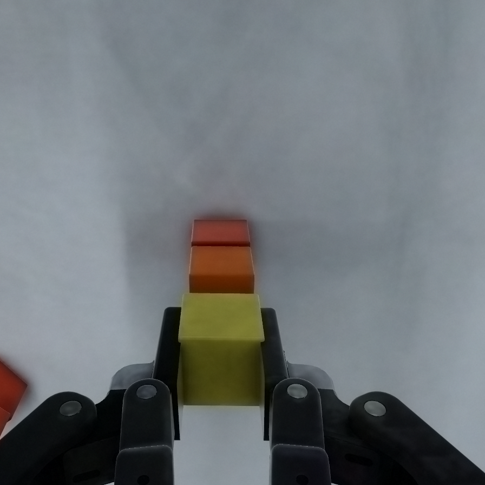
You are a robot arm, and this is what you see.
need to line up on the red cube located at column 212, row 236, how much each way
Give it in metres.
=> 0.003 meters left, 0.007 meters up.
